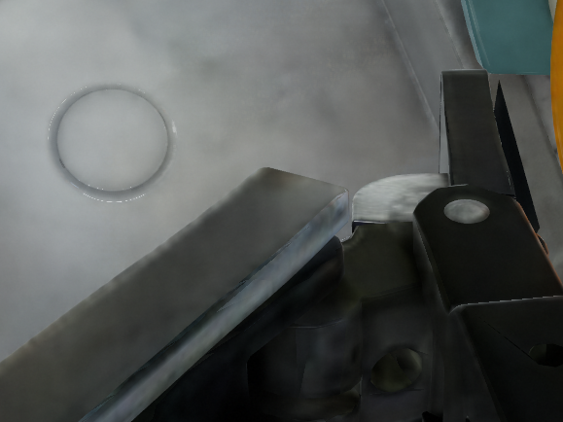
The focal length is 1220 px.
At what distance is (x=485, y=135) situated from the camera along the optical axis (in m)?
0.143

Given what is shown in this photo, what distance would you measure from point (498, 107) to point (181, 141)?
0.268 metres

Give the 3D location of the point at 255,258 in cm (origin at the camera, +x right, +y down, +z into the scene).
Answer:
(-0.2, 0.4, 10.7)

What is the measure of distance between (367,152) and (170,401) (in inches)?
12.76

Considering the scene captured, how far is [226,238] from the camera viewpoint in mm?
110

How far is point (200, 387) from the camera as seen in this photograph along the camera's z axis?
105mm

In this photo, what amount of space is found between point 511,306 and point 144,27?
313 millimetres

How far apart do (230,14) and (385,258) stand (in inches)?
11.19

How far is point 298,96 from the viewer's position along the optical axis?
411 mm

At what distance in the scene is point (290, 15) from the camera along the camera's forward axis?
399mm

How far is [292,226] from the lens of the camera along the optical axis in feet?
0.365

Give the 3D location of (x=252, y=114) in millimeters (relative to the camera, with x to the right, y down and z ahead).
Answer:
(-10, -33, 412)

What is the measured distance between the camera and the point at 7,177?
0.414 m

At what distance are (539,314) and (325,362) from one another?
26 millimetres

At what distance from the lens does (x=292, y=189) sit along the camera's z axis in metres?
0.117

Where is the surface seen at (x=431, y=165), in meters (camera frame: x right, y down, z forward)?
(0.052, -0.016, 0.424)

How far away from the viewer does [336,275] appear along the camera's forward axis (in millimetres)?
115
